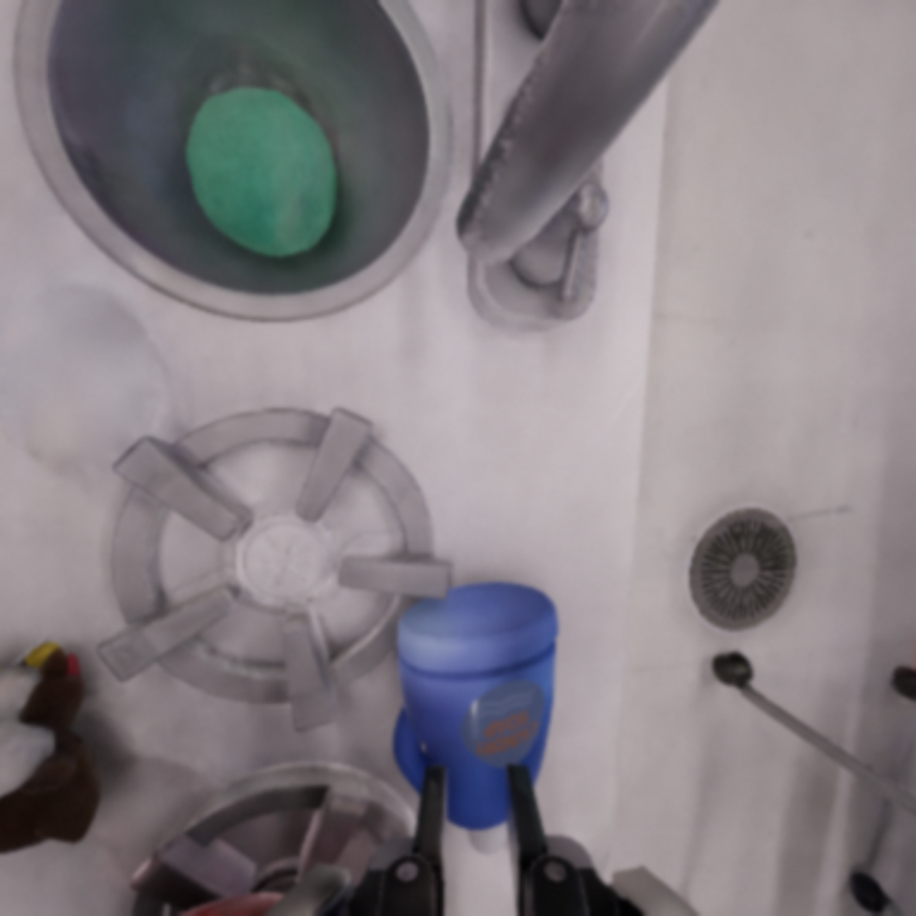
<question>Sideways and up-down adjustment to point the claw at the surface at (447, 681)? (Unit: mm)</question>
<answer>Correction is 11 millimeters left and 26 millimeters up.</answer>
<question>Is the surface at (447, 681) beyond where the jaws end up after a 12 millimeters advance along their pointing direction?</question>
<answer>Yes</answer>
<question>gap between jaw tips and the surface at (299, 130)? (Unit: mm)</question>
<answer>Roughly 271 millimeters.</answer>
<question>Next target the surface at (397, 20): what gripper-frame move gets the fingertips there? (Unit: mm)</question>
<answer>It needs 33 millimeters left, 299 millimeters up and 30 millimeters forward.</answer>
